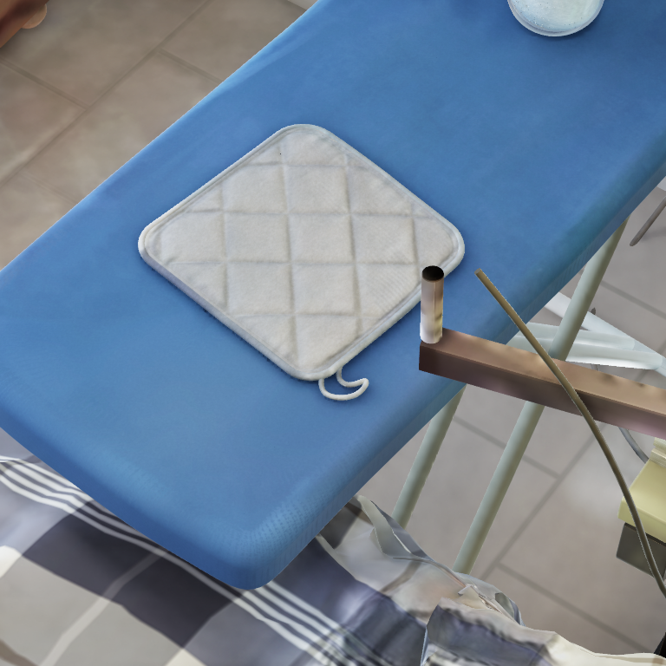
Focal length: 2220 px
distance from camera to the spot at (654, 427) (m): 1.31
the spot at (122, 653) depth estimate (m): 1.80
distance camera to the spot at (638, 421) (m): 1.31
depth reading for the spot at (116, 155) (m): 3.16
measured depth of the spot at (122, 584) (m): 1.81
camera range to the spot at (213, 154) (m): 1.92
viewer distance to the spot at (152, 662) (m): 1.80
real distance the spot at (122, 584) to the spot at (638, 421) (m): 0.63
